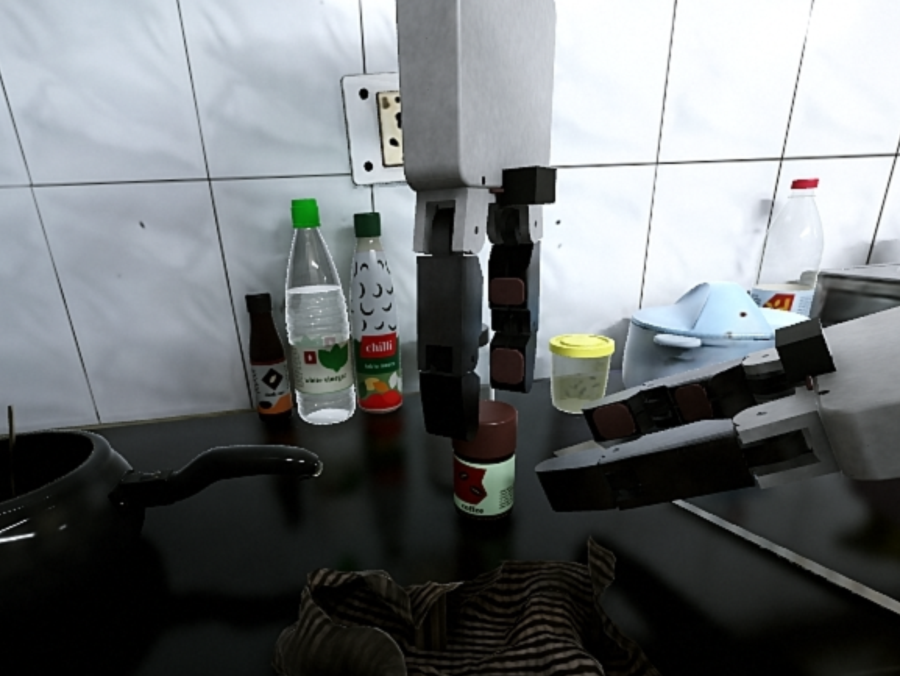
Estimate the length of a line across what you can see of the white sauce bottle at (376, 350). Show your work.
Physical size: about 22.6 cm
Edge pixels: (367, 237), (381, 413)
Apparent size = sqrt((381 - 367)^2 + (413 - 237)^2) = 177 px
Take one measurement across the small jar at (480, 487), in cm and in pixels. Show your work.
Physical size: about 5.1 cm
Edge pixels: (453, 487), (514, 487)
Apparent size = 514 - 453 = 61 px
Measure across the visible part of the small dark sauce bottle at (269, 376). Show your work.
Physical size: about 14.5 cm
Edge pixels: (260, 312), (276, 422)
Apparent size = sqrt((276 - 260)^2 + (422 - 312)^2) = 111 px
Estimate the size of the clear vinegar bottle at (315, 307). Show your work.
Physical size: about 23.9 cm
Edge pixels: (304, 228), (331, 422)
Apparent size = sqrt((331 - 304)^2 + (422 - 228)^2) = 196 px
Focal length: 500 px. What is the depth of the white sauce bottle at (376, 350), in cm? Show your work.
Distance from the camera = focal length * physical size / apparent size = 500 * 22.6 / 177 = 63.8 cm
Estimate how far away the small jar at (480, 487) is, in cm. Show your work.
Distance from the camera = focal length * physical size / apparent size = 500 * 5.1 / 61 = 41.8 cm
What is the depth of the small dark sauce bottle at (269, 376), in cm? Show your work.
Distance from the camera = focal length * physical size / apparent size = 500 * 14.5 / 111 = 65.3 cm
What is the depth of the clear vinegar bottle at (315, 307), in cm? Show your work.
Distance from the camera = focal length * physical size / apparent size = 500 * 23.9 / 196 = 61.0 cm
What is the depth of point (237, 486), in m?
0.517
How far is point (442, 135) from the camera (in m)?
0.280
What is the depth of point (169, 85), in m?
0.572
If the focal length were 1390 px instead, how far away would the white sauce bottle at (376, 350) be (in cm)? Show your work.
Distance from the camera = focal length * physical size / apparent size = 1390 * 22.6 / 177 = 177.5 cm
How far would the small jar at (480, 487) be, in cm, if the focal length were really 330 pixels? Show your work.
Distance from the camera = focal length * physical size / apparent size = 330 * 5.1 / 61 = 27.6 cm
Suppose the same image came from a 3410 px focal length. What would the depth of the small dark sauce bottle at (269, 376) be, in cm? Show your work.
Distance from the camera = focal length * physical size / apparent size = 3410 * 14.5 / 111 = 445.5 cm
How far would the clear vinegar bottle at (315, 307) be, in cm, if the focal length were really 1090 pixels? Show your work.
Distance from the camera = focal length * physical size / apparent size = 1090 * 23.9 / 196 = 132.9 cm
